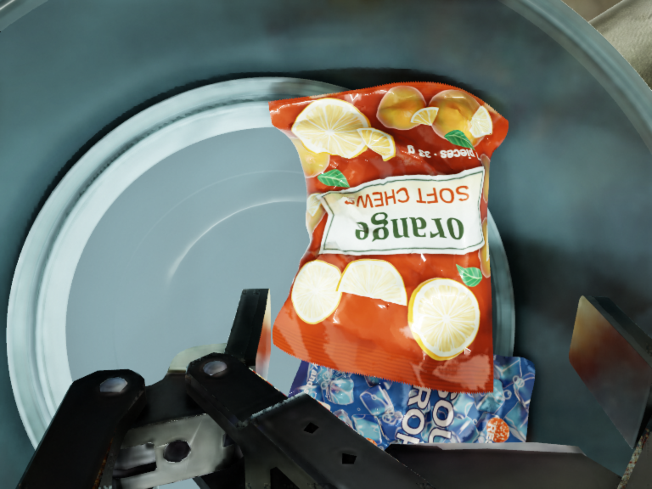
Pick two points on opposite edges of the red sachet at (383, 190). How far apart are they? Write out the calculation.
True size ≈ 12.1 cm
Endpoints: (373, 376), (390, 84)
Size in pixels = √((390 − 373)² + (376 − 84)²) = 292 px
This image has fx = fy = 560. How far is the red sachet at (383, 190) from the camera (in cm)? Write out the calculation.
Depth = focal length × true size / size in pixels = 560 × 12.1 / 292 = 23.2 cm
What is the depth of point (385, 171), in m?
0.236
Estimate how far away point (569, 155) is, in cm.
21.7
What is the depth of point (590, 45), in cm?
17.6
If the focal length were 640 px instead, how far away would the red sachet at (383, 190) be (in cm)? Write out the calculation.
Depth = focal length × true size / size in pixels = 640 × 12.1 / 292 = 26.5 cm
